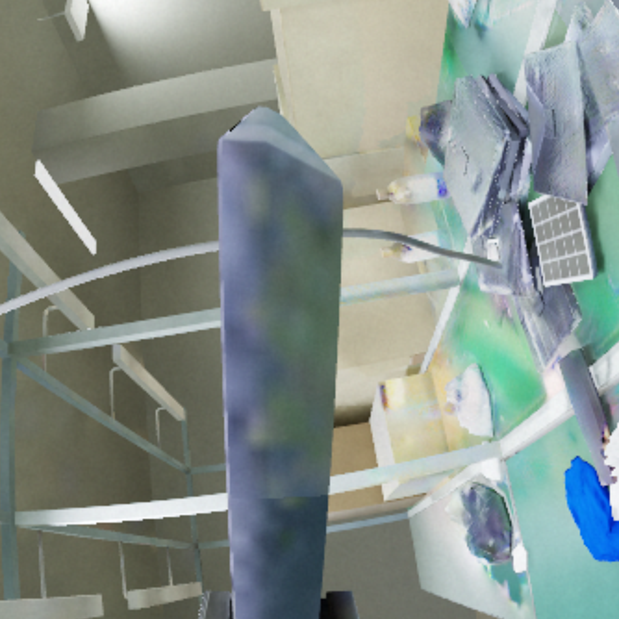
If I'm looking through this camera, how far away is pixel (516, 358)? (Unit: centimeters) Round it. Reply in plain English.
Pixel (516, 358) sits 113 centimeters from the camera.
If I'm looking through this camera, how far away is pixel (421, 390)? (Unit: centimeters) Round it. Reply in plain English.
Pixel (421, 390) sits 198 centimeters from the camera.
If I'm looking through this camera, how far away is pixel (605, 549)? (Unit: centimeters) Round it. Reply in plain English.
Pixel (605, 549) sits 74 centimeters from the camera.
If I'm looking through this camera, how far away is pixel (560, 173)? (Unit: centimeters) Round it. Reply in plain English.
Pixel (560, 173) sits 73 centimeters from the camera.
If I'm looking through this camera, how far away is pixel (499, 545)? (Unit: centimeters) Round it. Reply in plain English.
Pixel (499, 545) sits 130 centimeters from the camera.
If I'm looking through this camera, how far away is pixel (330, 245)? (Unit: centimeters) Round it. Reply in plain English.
Pixel (330, 245) sits 5 centimeters from the camera.
